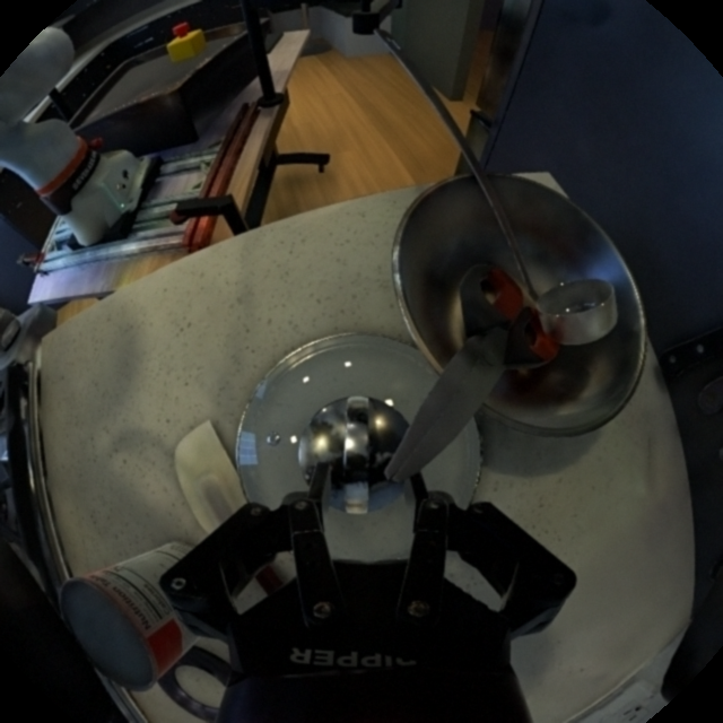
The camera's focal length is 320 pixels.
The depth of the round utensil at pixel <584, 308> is 22 centimeters.
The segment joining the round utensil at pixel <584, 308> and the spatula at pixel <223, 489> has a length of 32 centimeters.
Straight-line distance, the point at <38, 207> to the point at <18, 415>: 160 centimeters.
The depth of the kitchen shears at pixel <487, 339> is 18 centimeters.
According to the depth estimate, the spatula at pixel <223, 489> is 20 centimeters from the camera.
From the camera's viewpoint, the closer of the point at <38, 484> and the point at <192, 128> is the point at <38, 484>.
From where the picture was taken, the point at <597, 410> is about 16 centimeters away.
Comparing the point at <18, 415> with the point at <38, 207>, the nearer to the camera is the point at <18, 415>.
